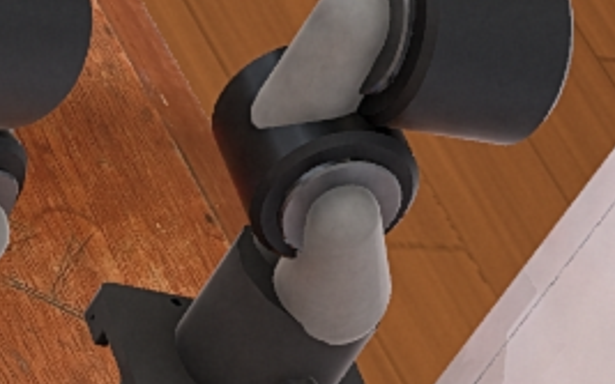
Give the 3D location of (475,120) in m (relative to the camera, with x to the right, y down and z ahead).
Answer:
(0.054, -0.023, 1.299)

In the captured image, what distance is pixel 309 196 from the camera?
1304mm

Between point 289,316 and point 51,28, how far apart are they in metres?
0.220

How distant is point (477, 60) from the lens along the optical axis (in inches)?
50.54

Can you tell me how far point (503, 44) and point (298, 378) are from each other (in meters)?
0.149

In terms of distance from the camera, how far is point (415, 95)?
1281 mm

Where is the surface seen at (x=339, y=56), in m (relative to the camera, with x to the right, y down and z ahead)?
(0.010, -0.043, 1.288)

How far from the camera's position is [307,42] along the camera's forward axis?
4.245ft

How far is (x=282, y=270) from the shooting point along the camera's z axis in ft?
4.417

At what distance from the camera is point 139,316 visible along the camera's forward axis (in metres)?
1.388

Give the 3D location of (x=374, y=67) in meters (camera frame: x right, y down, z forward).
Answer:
(0.021, -0.040, 1.292)

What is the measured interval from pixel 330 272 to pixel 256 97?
6.2cm

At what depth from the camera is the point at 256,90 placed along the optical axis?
4.326 feet

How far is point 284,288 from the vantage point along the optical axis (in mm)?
1347

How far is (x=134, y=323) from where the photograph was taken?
4.539 ft

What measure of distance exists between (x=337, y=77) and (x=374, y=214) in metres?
0.047
